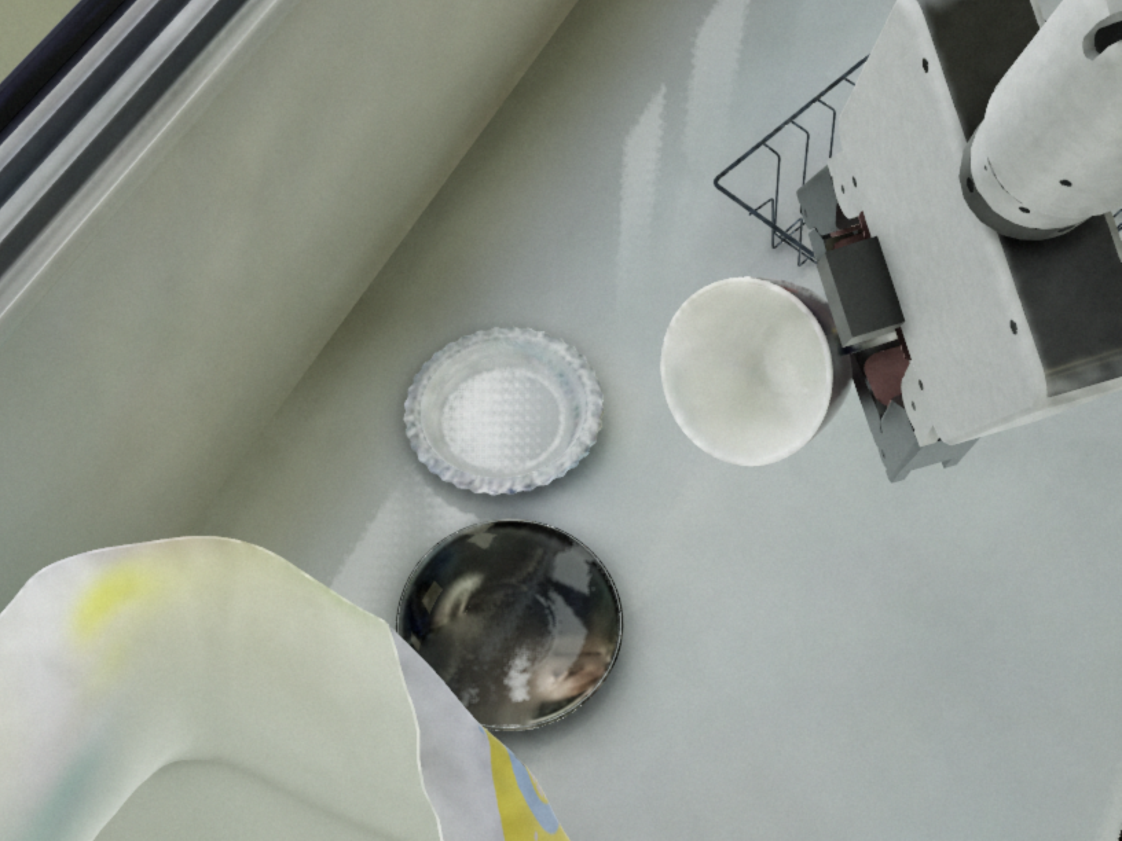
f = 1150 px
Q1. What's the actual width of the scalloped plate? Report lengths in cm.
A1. Close to 15.1 centimetres.

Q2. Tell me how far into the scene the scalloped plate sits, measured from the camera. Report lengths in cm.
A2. Somewhere near 90.8 centimetres.

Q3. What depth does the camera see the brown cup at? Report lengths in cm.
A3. Approximately 70.3 centimetres.

